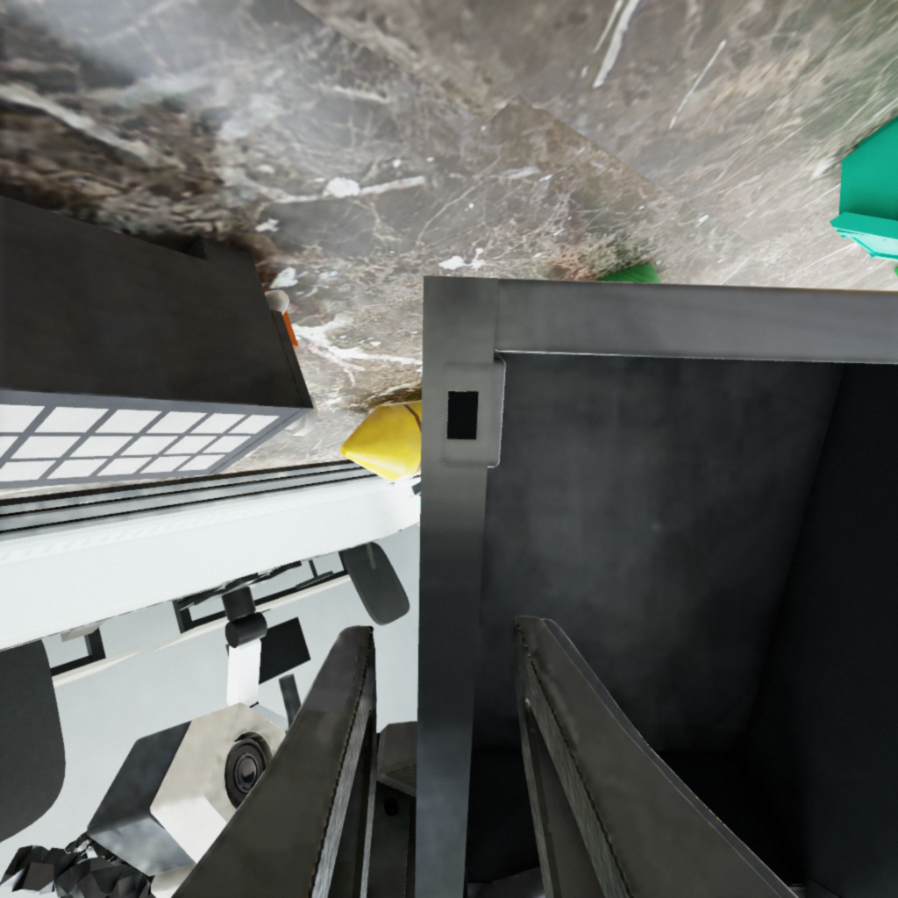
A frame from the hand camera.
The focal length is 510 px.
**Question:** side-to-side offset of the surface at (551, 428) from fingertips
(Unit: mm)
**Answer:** right 32

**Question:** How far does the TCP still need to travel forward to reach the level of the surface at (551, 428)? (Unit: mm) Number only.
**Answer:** 57

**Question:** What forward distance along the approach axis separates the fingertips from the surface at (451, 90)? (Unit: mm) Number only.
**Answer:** 84

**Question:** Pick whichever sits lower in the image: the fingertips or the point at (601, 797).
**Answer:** the point at (601, 797)

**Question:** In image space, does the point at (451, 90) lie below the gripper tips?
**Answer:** no

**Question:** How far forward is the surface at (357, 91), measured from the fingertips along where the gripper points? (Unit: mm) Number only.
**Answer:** 74

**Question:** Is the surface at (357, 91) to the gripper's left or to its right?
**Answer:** left

